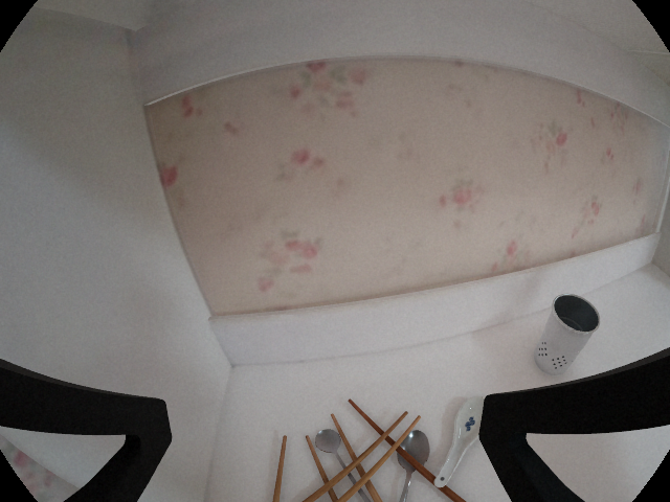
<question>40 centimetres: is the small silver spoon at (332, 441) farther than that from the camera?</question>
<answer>No</answer>
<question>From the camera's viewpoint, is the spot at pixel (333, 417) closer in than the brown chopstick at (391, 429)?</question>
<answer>No</answer>
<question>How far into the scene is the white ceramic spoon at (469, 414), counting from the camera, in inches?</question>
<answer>About 10.6 inches</answer>
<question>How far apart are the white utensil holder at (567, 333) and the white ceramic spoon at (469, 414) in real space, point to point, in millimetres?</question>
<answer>About 167 millimetres</answer>
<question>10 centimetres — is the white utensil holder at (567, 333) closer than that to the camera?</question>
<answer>No</answer>
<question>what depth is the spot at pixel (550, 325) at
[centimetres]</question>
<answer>About 27.7 centimetres</answer>
